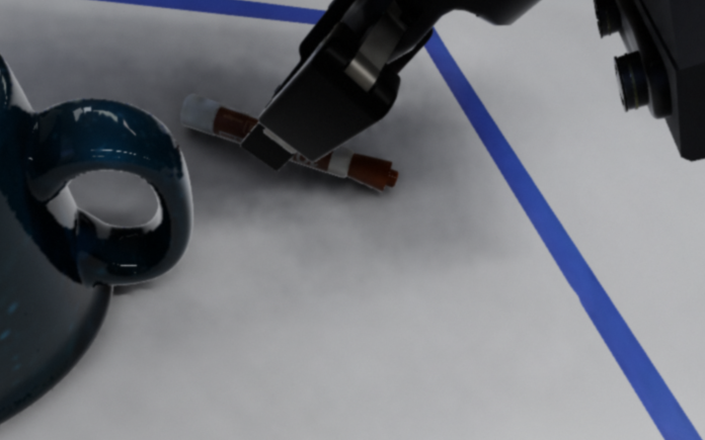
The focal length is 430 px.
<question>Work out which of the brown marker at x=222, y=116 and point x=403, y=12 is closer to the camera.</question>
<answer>Point x=403, y=12.</answer>
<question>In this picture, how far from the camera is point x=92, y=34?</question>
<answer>28.9 cm.</answer>
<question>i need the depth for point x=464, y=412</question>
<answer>18.3 cm.</answer>
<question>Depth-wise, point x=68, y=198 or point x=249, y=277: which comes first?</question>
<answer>Point x=68, y=198.</answer>
